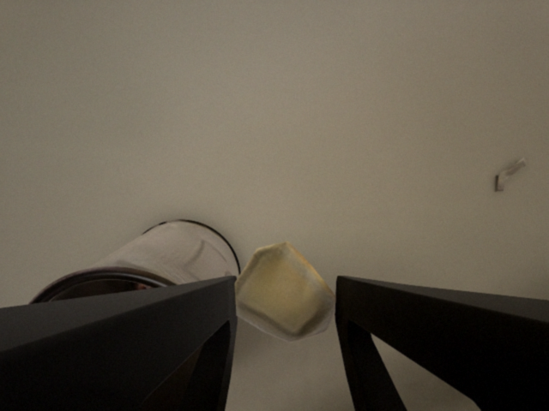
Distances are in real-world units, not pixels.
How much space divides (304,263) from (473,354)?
0.179ft

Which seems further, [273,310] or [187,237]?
[187,237]

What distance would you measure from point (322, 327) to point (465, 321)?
2.48 inches

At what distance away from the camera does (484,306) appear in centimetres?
3.1

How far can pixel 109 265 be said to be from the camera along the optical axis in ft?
0.43

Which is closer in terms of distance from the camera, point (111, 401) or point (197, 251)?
point (111, 401)

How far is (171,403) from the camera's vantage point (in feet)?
0.51

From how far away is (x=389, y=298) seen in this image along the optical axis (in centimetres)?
5.0

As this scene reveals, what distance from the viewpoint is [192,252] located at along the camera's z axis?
0.537 feet

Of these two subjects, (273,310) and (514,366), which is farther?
(273,310)

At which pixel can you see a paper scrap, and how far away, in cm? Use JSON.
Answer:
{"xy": [515, 169], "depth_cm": 20.5}

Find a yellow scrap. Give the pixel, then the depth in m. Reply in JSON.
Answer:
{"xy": [300, 297], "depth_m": 0.085}

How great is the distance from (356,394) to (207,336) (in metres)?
0.04

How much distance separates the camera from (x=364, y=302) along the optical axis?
62 mm

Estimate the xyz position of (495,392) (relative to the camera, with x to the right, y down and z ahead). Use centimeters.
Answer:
(2.1, 1.8, 2.8)

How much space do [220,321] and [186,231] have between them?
0.436 feet

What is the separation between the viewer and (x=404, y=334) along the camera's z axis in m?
0.04

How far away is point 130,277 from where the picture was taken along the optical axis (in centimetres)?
11.8

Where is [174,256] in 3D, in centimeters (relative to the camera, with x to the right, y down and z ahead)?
(-5.0, 2.6, 14.9)
